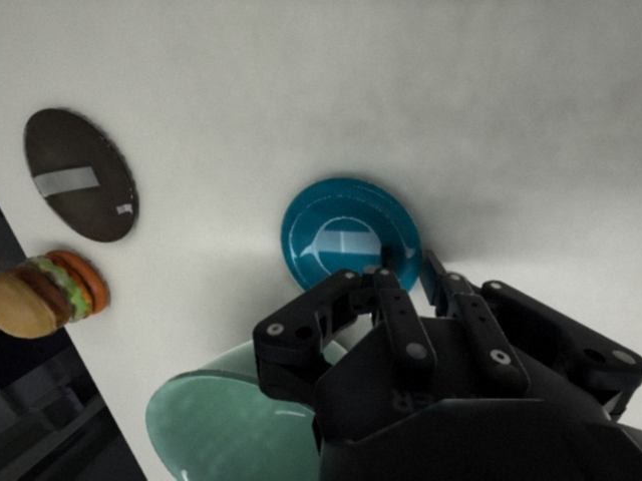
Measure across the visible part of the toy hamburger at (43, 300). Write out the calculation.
True size ≈ 7.2 cm
Edges: (25, 260), (57, 328)
Size in pixels = √((57 − 25)² + (328 − 260)²) = 75 px
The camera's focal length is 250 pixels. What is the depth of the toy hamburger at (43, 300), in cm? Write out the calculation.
Depth = focal length × true size ÷ size in pixels = 250 × 7.2 ÷ 75 = 24.0 cm
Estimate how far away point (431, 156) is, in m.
0.151
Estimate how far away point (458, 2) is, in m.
0.124
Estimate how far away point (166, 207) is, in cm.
21.1
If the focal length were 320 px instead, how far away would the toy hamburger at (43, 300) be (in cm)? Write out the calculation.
Depth = focal length × true size ÷ size in pixels = 320 × 7.2 ÷ 75 = 30.7 cm
